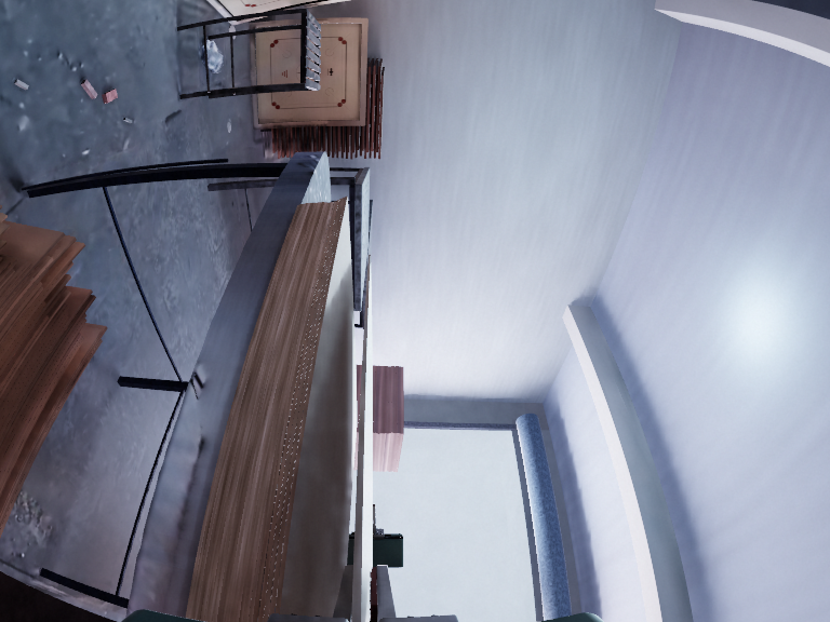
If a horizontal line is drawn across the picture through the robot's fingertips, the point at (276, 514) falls above it.
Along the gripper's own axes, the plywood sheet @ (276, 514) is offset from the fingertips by 6 centimetres left, 1 centimetre up and 8 centimetres forward.
